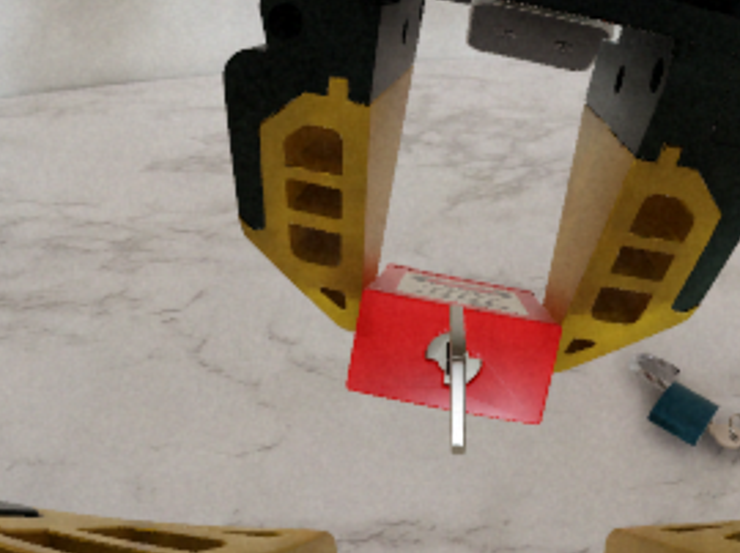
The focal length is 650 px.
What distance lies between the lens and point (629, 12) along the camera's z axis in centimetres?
8.2

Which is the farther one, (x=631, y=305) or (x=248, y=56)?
(x=631, y=305)

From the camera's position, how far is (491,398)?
12.1cm

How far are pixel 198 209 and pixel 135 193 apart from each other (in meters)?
0.047

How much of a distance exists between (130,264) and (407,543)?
0.202 m

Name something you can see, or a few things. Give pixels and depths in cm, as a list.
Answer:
- small blue padlock (689, 414): 24.5 cm

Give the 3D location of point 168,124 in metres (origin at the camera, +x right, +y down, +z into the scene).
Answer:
(-0.154, -0.110, 0.464)

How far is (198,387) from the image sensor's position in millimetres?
264

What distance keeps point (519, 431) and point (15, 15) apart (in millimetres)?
490

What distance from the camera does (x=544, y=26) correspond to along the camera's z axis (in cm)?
16.9

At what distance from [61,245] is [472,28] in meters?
0.258

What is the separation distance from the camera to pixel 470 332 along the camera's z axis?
0.120m

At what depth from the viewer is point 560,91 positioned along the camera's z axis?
1.924ft

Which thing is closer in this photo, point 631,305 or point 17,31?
point 631,305

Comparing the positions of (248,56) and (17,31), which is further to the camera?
(17,31)

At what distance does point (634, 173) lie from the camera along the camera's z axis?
0.098 meters

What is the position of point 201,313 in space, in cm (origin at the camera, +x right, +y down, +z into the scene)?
(-8.0, 1.9, 30.1)

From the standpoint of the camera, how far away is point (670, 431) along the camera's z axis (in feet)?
0.812
